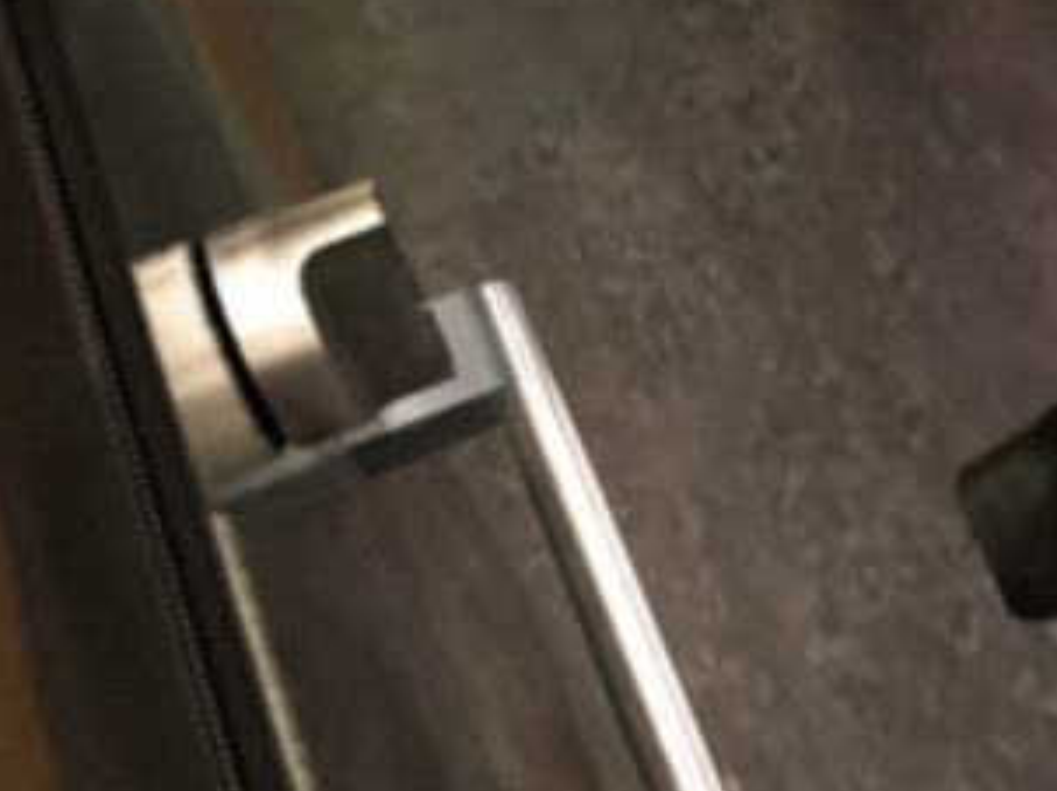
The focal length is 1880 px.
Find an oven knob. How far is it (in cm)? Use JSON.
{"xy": [344, 358], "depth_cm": 29.8}
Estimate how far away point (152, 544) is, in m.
0.220
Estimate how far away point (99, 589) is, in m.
0.218
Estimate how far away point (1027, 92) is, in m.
1.070
